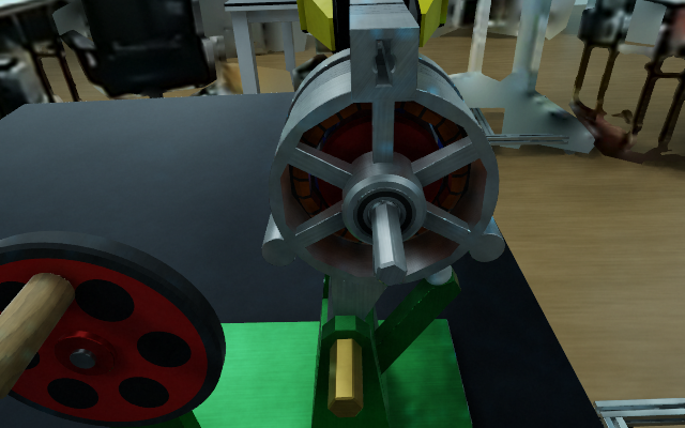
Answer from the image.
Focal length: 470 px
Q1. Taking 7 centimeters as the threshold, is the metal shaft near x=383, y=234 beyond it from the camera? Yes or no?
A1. Yes.

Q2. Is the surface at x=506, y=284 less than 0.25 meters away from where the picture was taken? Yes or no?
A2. No.

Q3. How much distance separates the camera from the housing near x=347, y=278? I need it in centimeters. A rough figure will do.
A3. About 22 centimeters.

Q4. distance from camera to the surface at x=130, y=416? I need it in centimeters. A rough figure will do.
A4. About 22 centimeters.

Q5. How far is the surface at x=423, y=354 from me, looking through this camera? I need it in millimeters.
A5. About 325 millimeters.

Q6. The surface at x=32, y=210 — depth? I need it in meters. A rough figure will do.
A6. About 0.53 meters.

